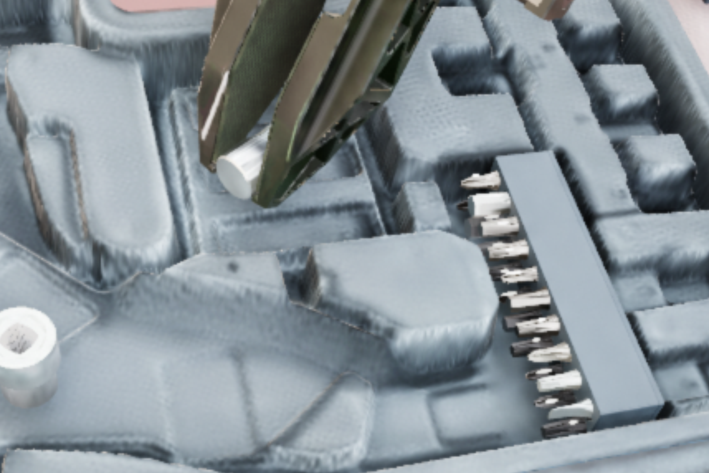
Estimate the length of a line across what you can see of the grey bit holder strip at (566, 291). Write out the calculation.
Actual span ≈ 2.3 cm
Edge pixels: (525, 310), (606, 274)
Span in pixels = sqrt((606 - 525)^2 + (310 - 274)^2) = 89 px
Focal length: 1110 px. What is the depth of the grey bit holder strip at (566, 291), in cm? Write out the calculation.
Depth = focal length * actual span / span in pixels = 1110 * 2.3 / 89 = 28.7 cm
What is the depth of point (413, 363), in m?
0.277
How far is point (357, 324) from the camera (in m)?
0.272
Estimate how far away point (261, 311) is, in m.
0.273
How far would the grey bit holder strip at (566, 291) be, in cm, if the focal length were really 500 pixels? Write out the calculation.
Depth = focal length * actual span / span in pixels = 500 * 2.3 / 89 = 12.9 cm
